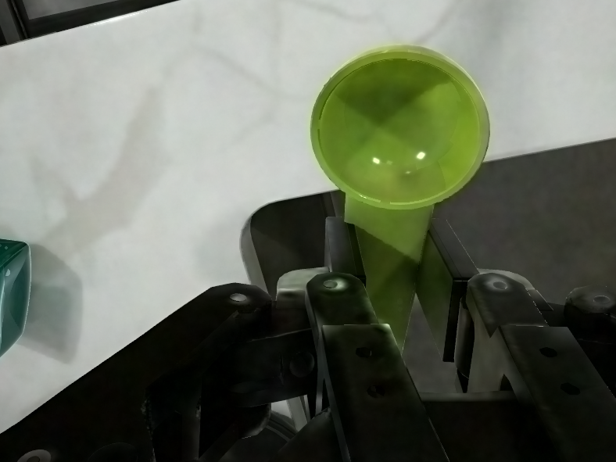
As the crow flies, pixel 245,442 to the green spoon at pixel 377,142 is 0.190 metres.
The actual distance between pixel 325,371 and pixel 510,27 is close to 0.169 metres.
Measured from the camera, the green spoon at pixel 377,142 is 0.159 metres away.
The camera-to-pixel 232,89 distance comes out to 0.238 metres.
